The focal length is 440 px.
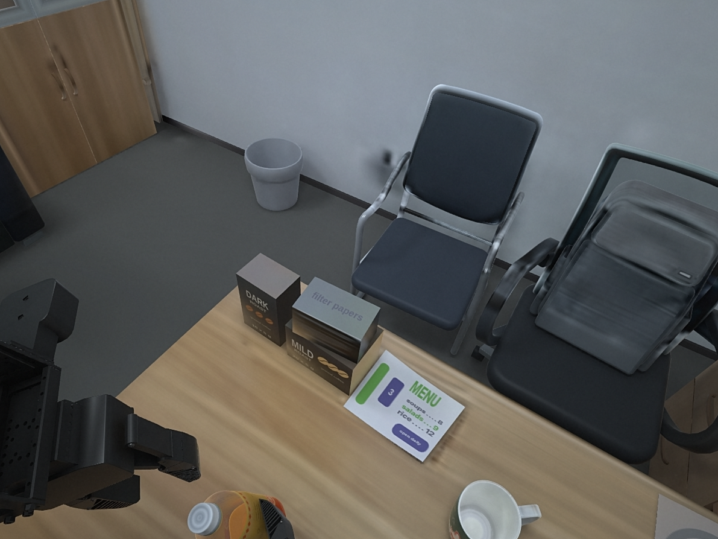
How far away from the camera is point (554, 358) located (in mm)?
1321

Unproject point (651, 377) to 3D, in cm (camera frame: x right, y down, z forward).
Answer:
(86.0, 31.8, 130.1)

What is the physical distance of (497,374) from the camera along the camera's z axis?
1.275 metres

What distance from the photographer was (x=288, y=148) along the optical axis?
224.9 centimetres

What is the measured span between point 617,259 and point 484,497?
811 mm

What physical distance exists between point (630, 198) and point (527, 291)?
457 mm

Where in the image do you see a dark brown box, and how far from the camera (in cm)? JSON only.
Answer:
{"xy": [267, 287], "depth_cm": 79.4}

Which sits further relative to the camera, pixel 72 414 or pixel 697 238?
pixel 697 238

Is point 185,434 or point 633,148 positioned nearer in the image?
point 185,434

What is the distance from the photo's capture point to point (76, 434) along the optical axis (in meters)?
0.318

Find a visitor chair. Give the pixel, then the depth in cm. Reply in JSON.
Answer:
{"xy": [451, 143], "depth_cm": 158.5}

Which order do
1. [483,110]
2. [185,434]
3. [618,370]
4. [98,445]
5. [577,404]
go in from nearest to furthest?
1. [98,445]
2. [185,434]
3. [577,404]
4. [618,370]
5. [483,110]

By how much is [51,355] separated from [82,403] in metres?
0.042

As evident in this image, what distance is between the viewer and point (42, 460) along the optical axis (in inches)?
11.29

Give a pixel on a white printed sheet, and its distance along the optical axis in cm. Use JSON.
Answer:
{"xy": [397, 393], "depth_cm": 83.8}

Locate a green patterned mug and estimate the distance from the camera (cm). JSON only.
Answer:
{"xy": [485, 519], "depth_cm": 69.9}

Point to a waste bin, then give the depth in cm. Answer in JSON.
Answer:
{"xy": [273, 174], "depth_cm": 206.6}

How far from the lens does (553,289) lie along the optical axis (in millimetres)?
1328

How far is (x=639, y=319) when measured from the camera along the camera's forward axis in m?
1.215

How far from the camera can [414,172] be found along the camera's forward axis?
5.495 ft

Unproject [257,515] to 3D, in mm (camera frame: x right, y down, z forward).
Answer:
(-126, 305, 554)

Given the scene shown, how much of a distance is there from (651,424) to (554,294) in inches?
16.58
